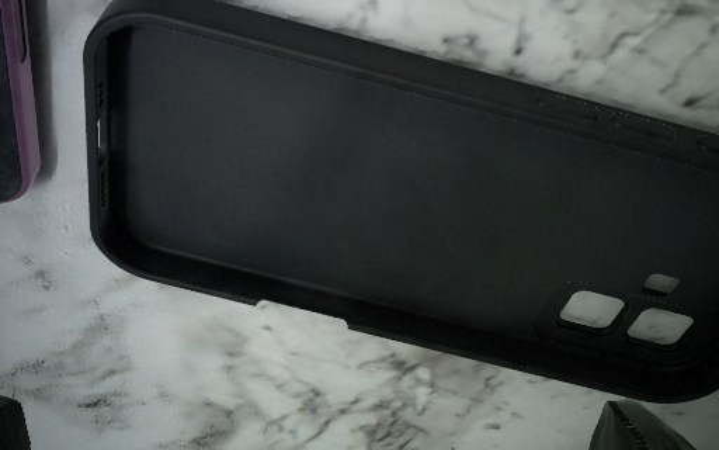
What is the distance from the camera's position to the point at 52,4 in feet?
0.498

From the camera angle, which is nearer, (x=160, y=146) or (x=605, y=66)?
(x=605, y=66)

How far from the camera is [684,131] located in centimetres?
14.9

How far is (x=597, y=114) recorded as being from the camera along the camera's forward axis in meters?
0.145

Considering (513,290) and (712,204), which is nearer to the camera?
(712,204)

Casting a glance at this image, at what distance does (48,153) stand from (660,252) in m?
0.135

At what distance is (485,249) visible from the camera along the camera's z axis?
0.597 ft

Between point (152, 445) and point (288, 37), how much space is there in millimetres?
179

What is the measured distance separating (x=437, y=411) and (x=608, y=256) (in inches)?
3.29

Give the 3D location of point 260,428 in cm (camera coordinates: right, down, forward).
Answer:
(-3.1, 6.4, 25.8)

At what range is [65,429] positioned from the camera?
0.897 feet

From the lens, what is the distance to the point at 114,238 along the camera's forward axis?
0.624ft

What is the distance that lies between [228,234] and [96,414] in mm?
108

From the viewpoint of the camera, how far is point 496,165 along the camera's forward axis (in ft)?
0.538

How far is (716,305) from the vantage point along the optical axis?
185mm

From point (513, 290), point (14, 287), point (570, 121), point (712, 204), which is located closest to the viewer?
point (570, 121)

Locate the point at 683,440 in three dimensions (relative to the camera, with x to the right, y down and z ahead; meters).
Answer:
(0.042, 0.028, 0.106)
